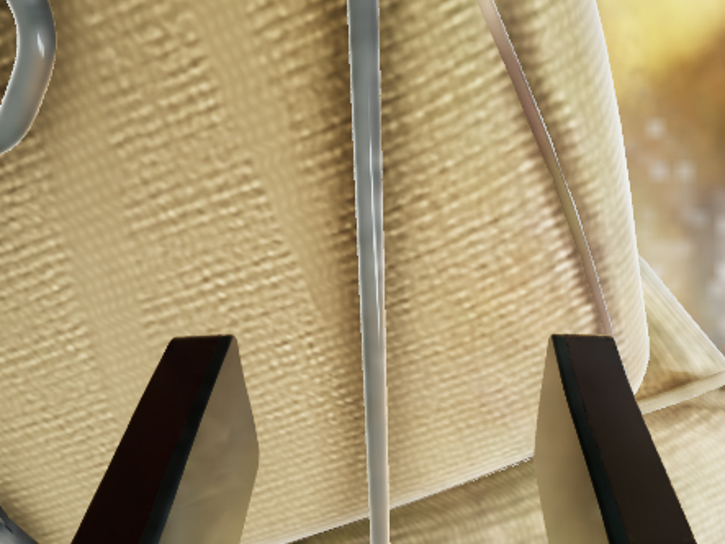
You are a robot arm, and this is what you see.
pixel (401, 323) along-axis offset from the fingertips: 8.1 centimeters
pixel (377, 415) in-plane fingertip correction: Left 0.8 centimeters; down 7.7 centimeters
pixel (599, 190) lateral position vs fingertips: Right 4.8 centimeters
pixel (599, 190) depth value: 17.4 centimeters
fingertip approach offset of pixel (377, 415): 7.1 centimeters
